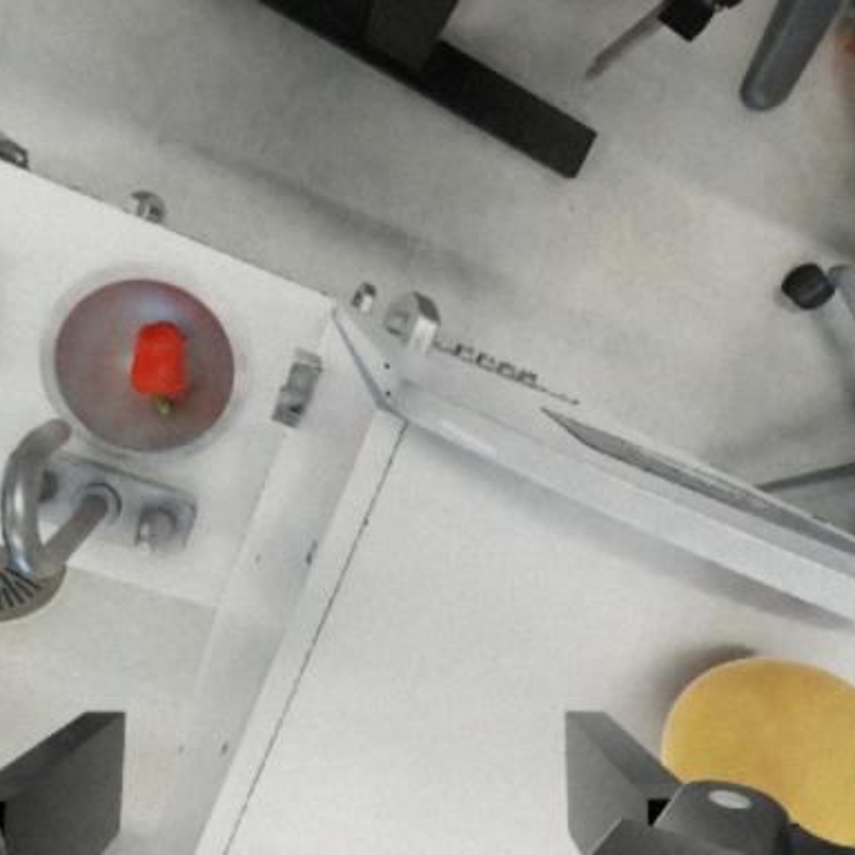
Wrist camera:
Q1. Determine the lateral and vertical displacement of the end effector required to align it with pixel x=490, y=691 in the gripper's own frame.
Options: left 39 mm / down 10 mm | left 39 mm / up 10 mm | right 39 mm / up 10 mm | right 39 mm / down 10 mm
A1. right 39 mm / down 10 mm

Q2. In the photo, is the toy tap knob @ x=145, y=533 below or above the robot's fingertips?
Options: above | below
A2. above

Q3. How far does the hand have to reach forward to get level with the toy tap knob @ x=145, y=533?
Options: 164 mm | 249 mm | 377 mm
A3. 377 mm

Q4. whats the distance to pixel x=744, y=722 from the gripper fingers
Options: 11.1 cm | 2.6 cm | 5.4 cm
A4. 11.1 cm

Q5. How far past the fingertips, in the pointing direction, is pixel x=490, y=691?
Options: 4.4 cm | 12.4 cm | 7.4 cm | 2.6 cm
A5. 7.4 cm

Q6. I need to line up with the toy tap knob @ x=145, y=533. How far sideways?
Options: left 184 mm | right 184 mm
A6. left 184 mm

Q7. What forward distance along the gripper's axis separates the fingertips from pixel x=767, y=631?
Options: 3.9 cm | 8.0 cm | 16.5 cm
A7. 8.0 cm

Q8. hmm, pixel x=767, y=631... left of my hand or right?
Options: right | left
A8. right

